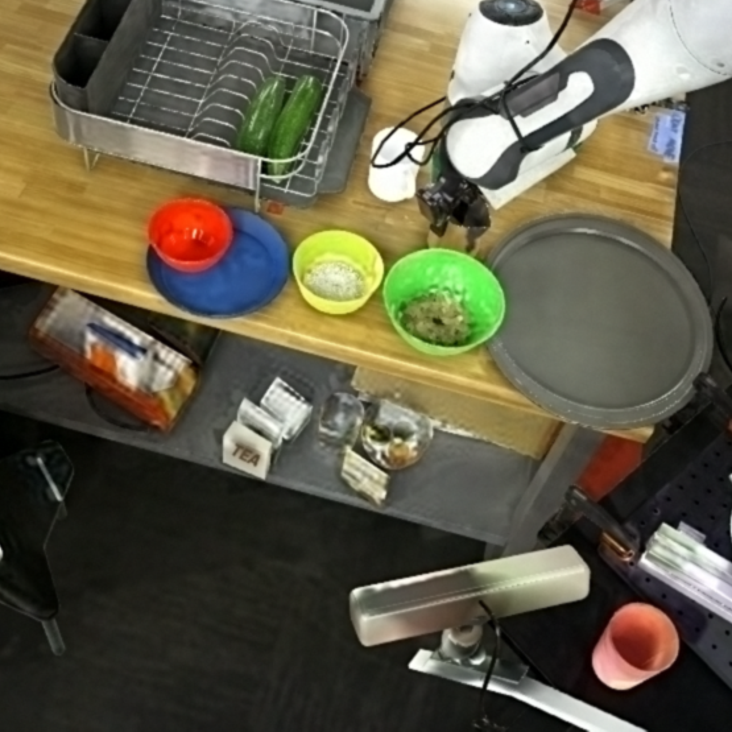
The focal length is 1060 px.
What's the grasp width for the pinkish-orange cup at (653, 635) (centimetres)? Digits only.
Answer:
7
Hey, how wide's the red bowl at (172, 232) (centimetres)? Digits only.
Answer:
11
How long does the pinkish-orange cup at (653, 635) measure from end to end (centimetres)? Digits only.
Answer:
10
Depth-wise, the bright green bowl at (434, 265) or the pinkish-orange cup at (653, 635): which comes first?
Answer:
pinkish-orange cup
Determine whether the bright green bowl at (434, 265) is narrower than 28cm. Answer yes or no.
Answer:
Yes
